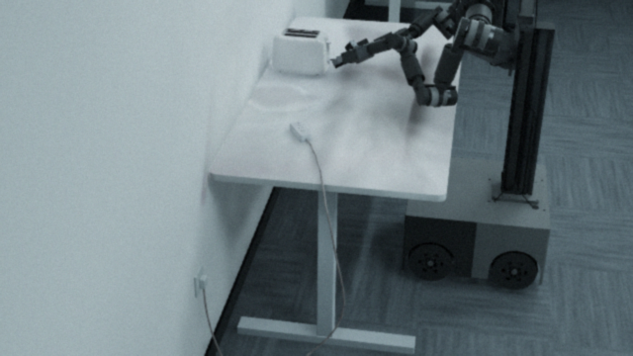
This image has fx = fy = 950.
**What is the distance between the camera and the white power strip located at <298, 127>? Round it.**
3.5 m

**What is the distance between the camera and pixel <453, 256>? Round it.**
3.9 m

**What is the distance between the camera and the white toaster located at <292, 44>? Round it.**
3.9 m

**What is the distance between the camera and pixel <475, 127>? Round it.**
5.2 m

